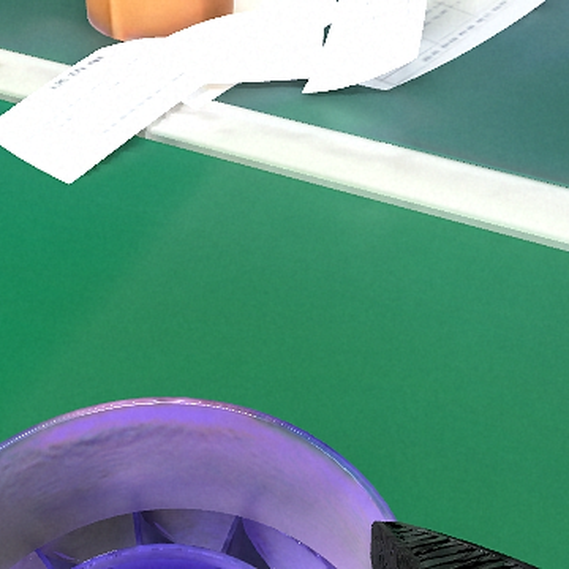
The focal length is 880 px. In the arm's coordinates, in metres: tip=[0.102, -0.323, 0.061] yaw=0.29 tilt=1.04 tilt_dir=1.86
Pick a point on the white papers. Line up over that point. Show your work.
White papers: at (242, 41)
Spot straight below the gripper: below the image
Gap right in the image: about 0.029 m
Gap up in the image: about 0.396 m
Image right, in the arm's axes = (cos(yaw), sin(yaw)) = (cos(0.29), sin(0.29)) = (0.958, 0.286)
Image up, in the arm's axes = (-sin(yaw), cos(yaw)) = (-0.286, 0.958)
Move = gap right * image right + gap up * image up = 0.029 * (0.958, 0.286) + 0.396 * (-0.286, 0.958) = (-0.085, 0.388) m
Target = tip + move = (0.102, -0.323) + (-0.085, 0.388) = (0.017, 0.065) m
Distance to move = sqrt((-0.085)^2 + 0.388^2) = 0.397 m
Already lined up (within 0.02 m)? 0.397 >= 0.02, so no
